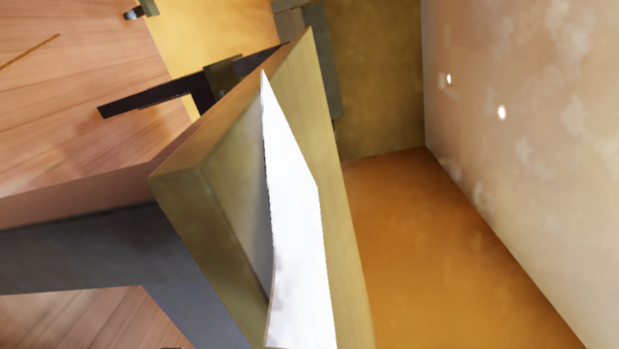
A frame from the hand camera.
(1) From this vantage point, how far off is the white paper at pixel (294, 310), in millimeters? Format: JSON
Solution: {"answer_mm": 135}
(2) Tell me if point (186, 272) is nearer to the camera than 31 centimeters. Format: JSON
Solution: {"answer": true}
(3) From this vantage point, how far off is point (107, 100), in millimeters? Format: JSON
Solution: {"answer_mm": 854}
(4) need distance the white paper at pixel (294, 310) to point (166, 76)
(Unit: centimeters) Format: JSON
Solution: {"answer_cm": 141.2}
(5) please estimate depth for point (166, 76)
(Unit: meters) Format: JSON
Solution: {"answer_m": 1.224}
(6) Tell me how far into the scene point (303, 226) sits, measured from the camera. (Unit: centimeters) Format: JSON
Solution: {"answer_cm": 20.6}
